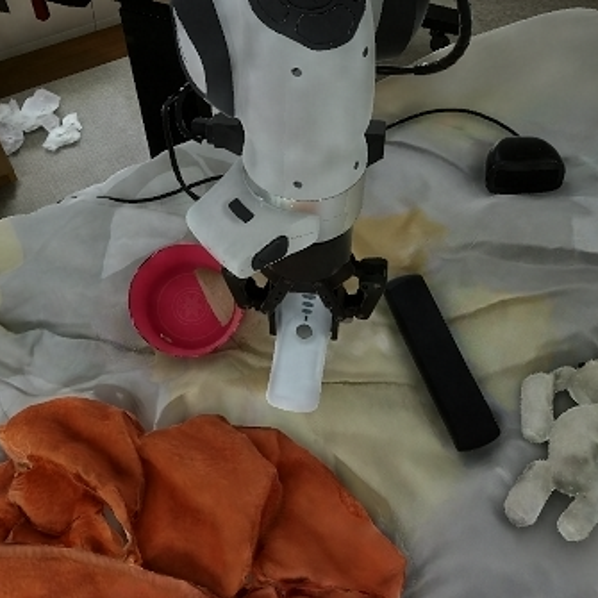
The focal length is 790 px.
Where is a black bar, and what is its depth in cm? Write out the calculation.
Location: (456, 411)
Endpoints: (397, 276), (482, 447)
Size in pixels = √((482 - 397)² + (447 - 276)²) = 191 px
True size ≈ 21.2 cm
Distance from the camera = focal length · true size / size in pixels = 790 · 21.2 / 191 = 87.7 cm
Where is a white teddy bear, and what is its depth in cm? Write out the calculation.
Location: (597, 423)
Endpoints: (563, 537), (589, 360)
Size in pixels = √((589 - 563)² + (537 - 360)²) = 179 px
True size ≈ 18.5 cm
Distance from the camera = focal length · true size / size in pixels = 790 · 18.5 / 179 = 81.6 cm
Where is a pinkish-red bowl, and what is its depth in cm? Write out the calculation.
Location: (172, 275)
Endpoints: (157, 251), (204, 353)
Size in pixels = √((204 - 157)² + (353 - 251)²) = 112 px
True size ≈ 11.6 cm
Distance from the camera = focal length · true size / size in pixels = 790 · 11.6 / 112 = 81.8 cm
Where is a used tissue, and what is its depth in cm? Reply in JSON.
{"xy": [43, 102], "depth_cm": 200.9}
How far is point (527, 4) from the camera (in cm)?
229.6
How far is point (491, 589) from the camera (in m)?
0.744
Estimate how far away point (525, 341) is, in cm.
85.7
